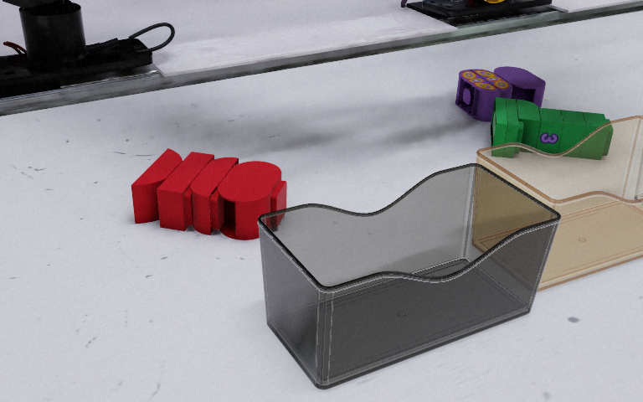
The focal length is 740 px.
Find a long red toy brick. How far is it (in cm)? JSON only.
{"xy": [181, 181], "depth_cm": 53.2}
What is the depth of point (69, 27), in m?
0.756
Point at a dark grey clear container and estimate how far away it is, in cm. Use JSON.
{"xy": [486, 244], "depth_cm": 48.8}
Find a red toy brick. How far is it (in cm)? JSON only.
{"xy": [210, 177], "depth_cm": 53.8}
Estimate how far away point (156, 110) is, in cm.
72.6
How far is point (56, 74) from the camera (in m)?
0.764
